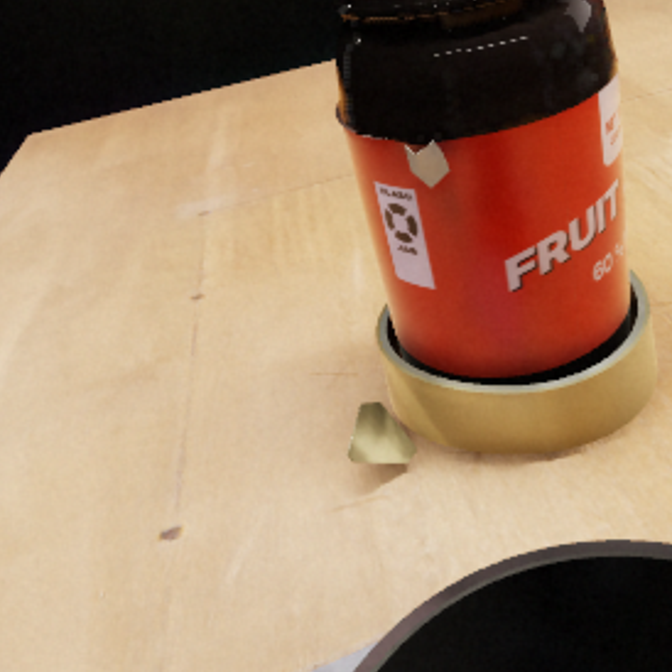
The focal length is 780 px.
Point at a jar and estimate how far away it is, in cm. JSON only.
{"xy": [469, 261], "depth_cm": 18.8}
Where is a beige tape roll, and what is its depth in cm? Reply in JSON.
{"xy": [425, 408], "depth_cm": 22.0}
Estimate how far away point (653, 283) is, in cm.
27.7
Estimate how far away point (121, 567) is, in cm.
21.5
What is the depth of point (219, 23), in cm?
58.7
